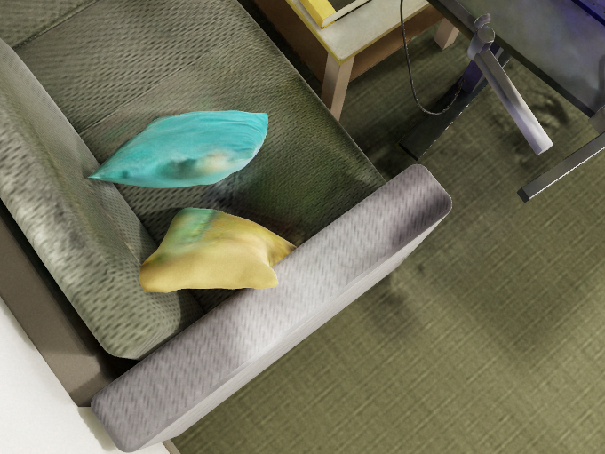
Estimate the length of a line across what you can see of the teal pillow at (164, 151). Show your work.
Actual size ~ 29.7 cm
Edges: (108, 157), (263, 141)
Apparent size = sqrt((263 - 108)**2 + (157 - 141)**2) = 156 px
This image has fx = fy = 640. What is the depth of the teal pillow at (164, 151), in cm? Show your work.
Depth = focal length * actual size / apparent size = 640 * 29.7 / 156 = 121.8 cm
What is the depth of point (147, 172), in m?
1.171
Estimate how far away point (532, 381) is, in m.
1.824
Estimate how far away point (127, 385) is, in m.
1.107
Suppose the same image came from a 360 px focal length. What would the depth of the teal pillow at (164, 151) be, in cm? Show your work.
Depth = focal length * actual size / apparent size = 360 * 29.7 / 156 = 68.5 cm
